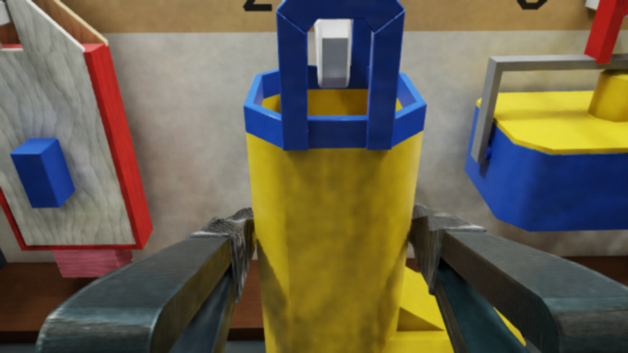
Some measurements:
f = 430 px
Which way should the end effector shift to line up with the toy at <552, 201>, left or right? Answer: The lateral correction needed for the toy at <552, 201> is to the right.
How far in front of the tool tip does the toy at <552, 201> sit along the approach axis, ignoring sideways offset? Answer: Along the gripper's pointing direction, the toy at <552, 201> lies ahead of the fingertips by 4.5 centimeters.
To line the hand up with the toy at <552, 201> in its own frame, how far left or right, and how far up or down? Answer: In the gripper's own frame, pointing the fingers straight at the toy at <552, 201> calls for a shift of 10.8 centimeters right and 2.5 centimeters down.
